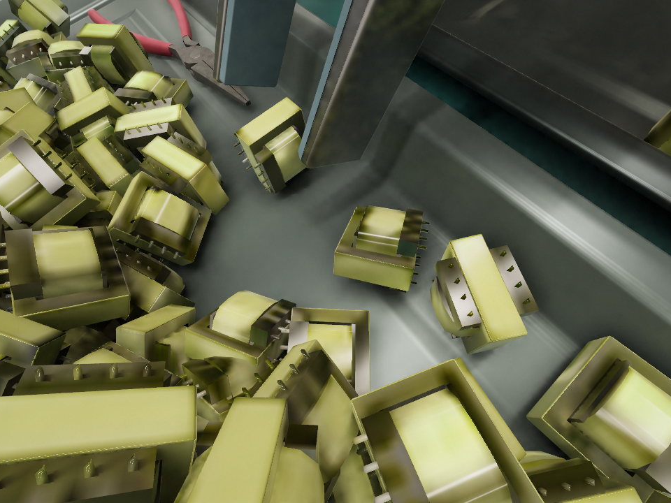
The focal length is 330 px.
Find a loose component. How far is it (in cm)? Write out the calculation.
Pixel: (284, 124)
Edge pixels: (258, 116), (297, 173)
Span in pixels = √((297 − 258)² + (173 − 116)²) = 69 px
True span ≈ 2.2 cm
Distance from the camera = focal length × true span / span in pixels = 330 × 2.2 / 69 = 10.5 cm
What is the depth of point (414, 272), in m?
0.095
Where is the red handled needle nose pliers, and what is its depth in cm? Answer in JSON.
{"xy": [203, 61], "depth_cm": 15.1}
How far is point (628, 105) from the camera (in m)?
0.116
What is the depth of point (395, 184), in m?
0.115
